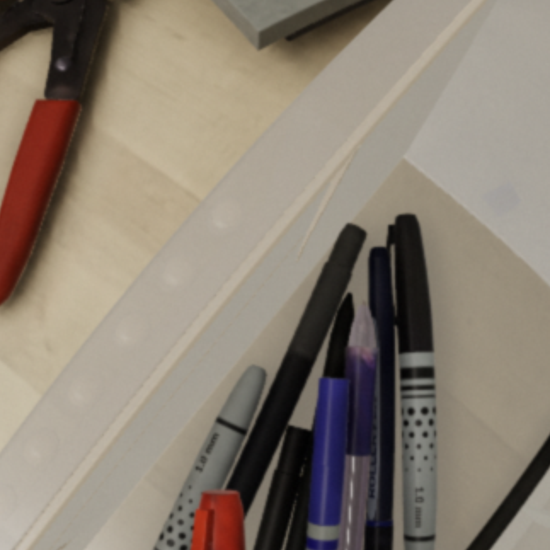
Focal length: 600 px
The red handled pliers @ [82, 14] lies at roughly 0.224 m from the camera.
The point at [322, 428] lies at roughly 0.186 m from the camera.
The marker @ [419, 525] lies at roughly 0.187 m from the camera.
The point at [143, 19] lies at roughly 0.238 m from the camera.
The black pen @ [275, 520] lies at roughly 0.186 m from the camera.
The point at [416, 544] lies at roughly 0.186 m from the camera.
